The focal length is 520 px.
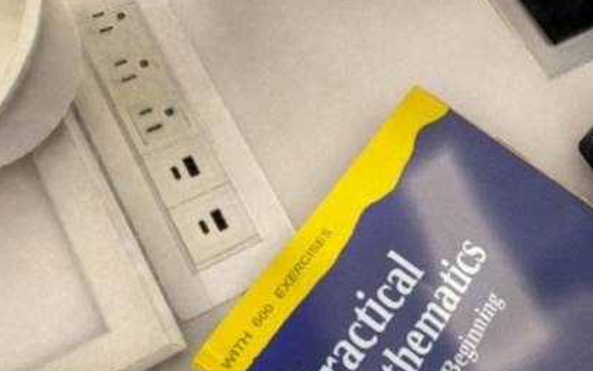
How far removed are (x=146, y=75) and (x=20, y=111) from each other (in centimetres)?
9.6

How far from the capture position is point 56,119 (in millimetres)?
305

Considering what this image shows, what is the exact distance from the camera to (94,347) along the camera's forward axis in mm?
277

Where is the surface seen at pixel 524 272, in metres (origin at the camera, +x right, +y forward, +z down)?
(0.118, 0.246, 0.045)

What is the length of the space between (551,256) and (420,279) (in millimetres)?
72

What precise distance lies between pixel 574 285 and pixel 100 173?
272mm

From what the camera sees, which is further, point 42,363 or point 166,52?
point 166,52

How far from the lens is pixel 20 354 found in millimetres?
296

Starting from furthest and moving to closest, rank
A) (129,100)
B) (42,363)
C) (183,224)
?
(129,100) > (183,224) > (42,363)

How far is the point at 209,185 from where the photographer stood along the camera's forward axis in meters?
0.33

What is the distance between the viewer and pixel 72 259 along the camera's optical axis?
1.024 feet

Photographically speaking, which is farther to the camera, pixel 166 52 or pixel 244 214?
pixel 166 52

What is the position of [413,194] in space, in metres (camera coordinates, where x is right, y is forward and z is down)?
(0.063, 0.268, 0.005)

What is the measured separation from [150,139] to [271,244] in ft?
0.32

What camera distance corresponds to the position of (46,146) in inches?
12.62

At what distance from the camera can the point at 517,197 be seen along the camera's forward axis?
0.857 ft

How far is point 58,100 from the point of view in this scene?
29.8 centimetres
